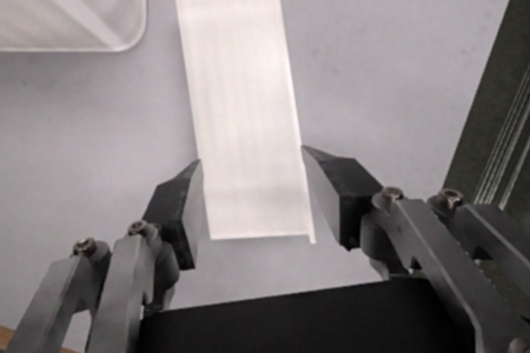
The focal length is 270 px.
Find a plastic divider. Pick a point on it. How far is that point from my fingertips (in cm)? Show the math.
Where the fingertips would meet: at (251, 158), depth ~ 14.2 cm
Plastic divider: at (253, 181), depth ~ 14.0 cm
Forward = object depth - fingertip depth = 14.0 - 14.2 = -0.2 cm
Right of the fingertips ~ 0.1 cm
Down from the fingertips ~ 1.2 cm
Total distance = sqrt(forward**2 + right**2 + down**2) = sqrt((-0.2)**2 + 0.1**2 + 1.2**2) = 1.2 cm
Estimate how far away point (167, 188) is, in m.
0.102
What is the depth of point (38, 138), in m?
0.163
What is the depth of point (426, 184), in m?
0.163
